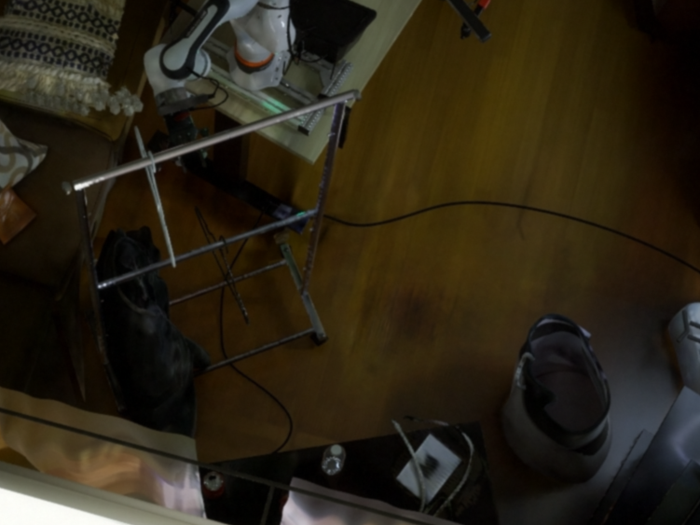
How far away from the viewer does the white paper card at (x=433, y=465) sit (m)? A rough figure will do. 5.4
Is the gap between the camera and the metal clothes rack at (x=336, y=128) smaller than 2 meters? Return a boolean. False
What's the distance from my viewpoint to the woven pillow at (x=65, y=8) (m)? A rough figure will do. 5.7
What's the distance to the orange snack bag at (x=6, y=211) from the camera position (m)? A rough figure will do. 5.5
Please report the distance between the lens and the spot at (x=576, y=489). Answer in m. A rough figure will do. 5.9
